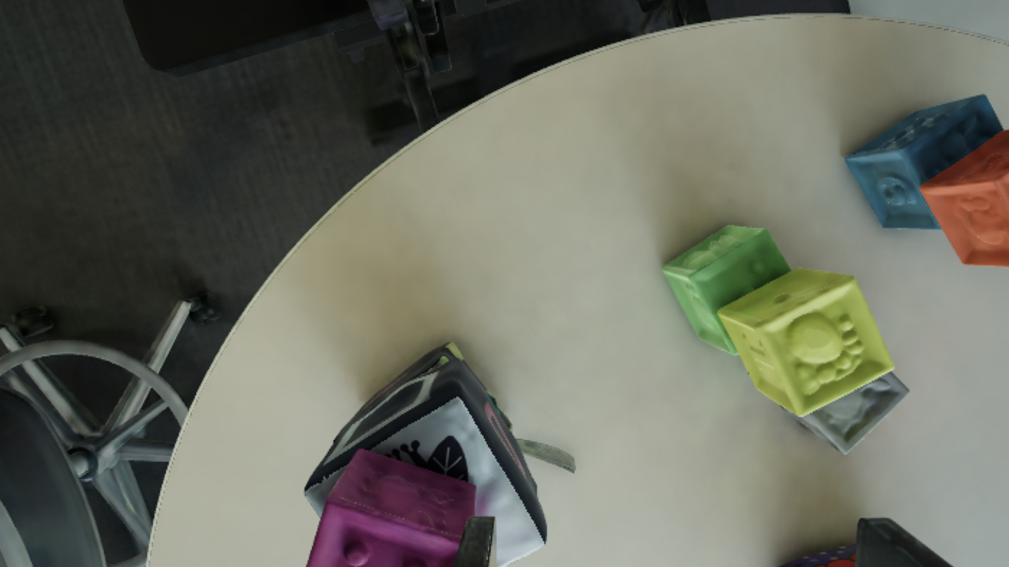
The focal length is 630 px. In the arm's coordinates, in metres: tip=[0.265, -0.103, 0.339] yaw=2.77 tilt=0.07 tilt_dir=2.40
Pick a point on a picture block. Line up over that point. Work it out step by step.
Picture block: at (419, 432)
Going straight down, the gripper lands at: (556, 342)
Gap right in the image ≈ -0.075 m
Gap up in the image ≈ -0.007 m
Image right, in the arm's axes = (cos(yaw), sin(yaw)) = (cos(2.77), sin(2.77)) = (-0.932, 0.363)
Image up, in the arm's axes = (-sin(yaw), cos(yaw)) = (-0.363, -0.932)
Move = gap right × image right + gap up × image up = -0.075 × (-0.932, 0.363) + (-0.007) × (-0.363, -0.932) = (0.072, -0.021) m
Goal = tip + move = (0.265, -0.103) + (0.072, -0.021) = (0.337, -0.124) m
Distance to move = √(0.072² + (-0.021)²) = 0.075 m
Already lined up (within 0.02 m)? 0.075 ≥ 0.02, so no
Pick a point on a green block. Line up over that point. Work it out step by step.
Green block: at (712, 282)
Going straight down, the gripper lands at: (556, 342)
Gap right in the image ≈ 0.085 m
Gap up in the image ≈ 0.044 m
Image right, in the arm's axes = (cos(yaw), sin(yaw)) = (cos(2.77), sin(2.77)) = (-0.932, 0.363)
Image up, in the arm's axes = (-sin(yaw), cos(yaw)) = (-0.363, -0.932)
Move = gap right × image right + gap up × image up = 0.085 × (-0.932, 0.363) + 0.044 × (-0.363, -0.932) = (-0.095, -0.010) m
Goal = tip + move = (0.265, -0.103) + (-0.095, -0.010) = (0.170, -0.113) m
Distance to move = √((-0.095)² + (-0.010)²) = 0.096 m
Already lined up (within 0.02 m)? 0.096 ≥ 0.02, so no
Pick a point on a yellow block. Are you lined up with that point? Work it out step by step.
Yellow block: at (780, 338)
Going straight down, the gripper lands at: (556, 342)
Gap right in the image ≈ 0.102 m
Gap up in the image ≈ 0.020 m
Image right, in the arm's axes = (cos(yaw), sin(yaw)) = (cos(2.77), sin(2.77)) = (-0.932, 0.363)
Image up, in the arm's axes = (-sin(yaw), cos(yaw)) = (-0.363, -0.932)
Move = gap right × image right + gap up × image up = 0.102 × (-0.932, 0.363) + 0.020 × (-0.363, -0.932) = (-0.102, 0.018) m
Goal = tip + move = (0.265, -0.103) + (-0.102, 0.018) = (0.163, -0.085) m
Distance to move = √((-0.102)² + 0.018²) = 0.104 m
Lined up (within 0.02 m)? 0.104 ≥ 0.02, so no
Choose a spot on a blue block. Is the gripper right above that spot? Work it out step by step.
Blue block: at (888, 191)
Going straight down, the gripper lands at: (556, 342)
Gap right in the image ≈ 0.206 m
Gap up in the image ≈ 0.094 m
Image right, in the arm's axes = (cos(yaw), sin(yaw)) = (cos(2.77), sin(2.77)) = (-0.932, 0.363)
Image up, in the arm's axes = (-sin(yaw), cos(yaw)) = (-0.363, -0.932)
Move = gap right × image right + gap up × image up = 0.206 × (-0.932, 0.363) + 0.094 × (-0.363, -0.932) = (-0.226, -0.013) m
Goal = tip + move = (0.265, -0.103) + (-0.226, -0.013) = (0.039, -0.116) m
Distance to move = √((-0.226)² + (-0.013)²) = 0.226 m
Lined up (within 0.02 m)? 0.226 ≥ 0.02, so no
